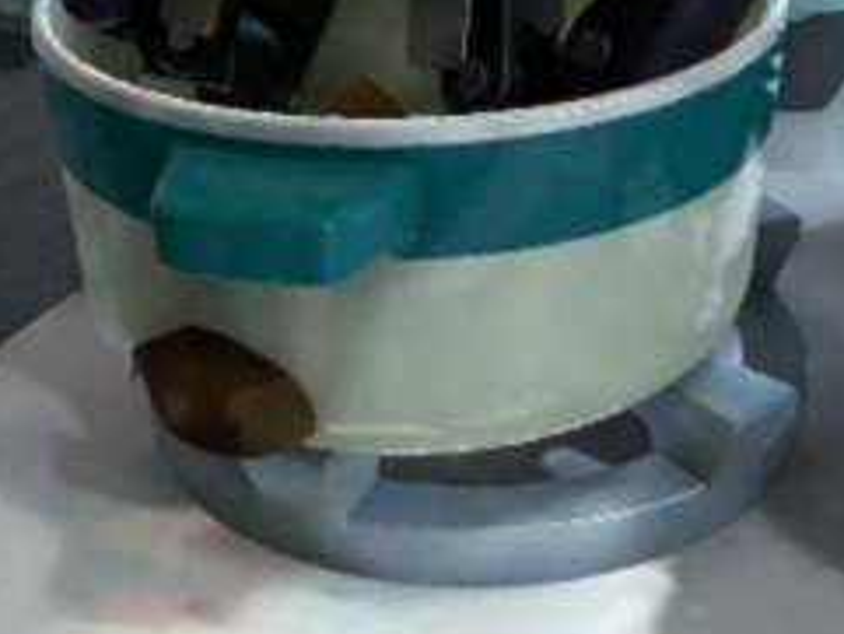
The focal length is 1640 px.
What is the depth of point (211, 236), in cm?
21.6
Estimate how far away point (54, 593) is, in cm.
28.3
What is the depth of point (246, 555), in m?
0.291
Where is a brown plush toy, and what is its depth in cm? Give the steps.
Location: (250, 408)
Edge pixels: (195, 448), (245, 347)
Apparent size = √((245 − 195)² + (448 − 347)²) = 113 px
True size ≈ 1.8 cm
Distance from the camera = focal length × true size ÷ apparent size = 1640 × 1.8 ÷ 113 = 26.1 cm
